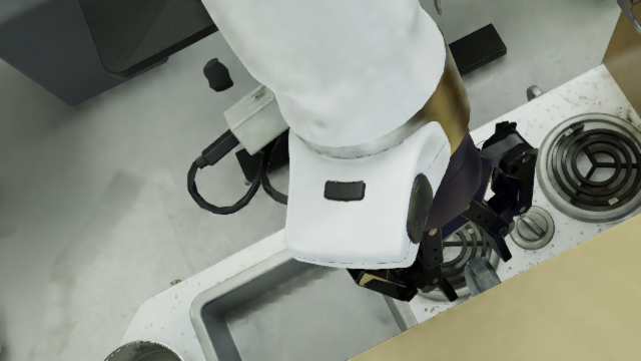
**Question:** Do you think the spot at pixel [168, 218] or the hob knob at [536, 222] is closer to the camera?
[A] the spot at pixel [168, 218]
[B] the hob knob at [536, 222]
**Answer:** B

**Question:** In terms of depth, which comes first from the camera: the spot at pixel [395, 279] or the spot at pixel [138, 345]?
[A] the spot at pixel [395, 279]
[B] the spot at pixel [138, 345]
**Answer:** A

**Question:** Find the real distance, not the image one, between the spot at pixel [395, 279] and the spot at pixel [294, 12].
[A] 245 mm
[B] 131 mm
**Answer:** A

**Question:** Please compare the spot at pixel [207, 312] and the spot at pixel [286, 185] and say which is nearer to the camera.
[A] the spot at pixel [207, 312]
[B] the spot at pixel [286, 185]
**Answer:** A

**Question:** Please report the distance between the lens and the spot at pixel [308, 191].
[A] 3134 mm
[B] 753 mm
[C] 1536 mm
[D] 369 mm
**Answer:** D

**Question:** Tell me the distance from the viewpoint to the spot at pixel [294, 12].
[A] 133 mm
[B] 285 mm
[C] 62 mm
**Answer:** B

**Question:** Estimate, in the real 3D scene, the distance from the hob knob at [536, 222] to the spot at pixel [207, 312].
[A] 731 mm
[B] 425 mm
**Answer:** B

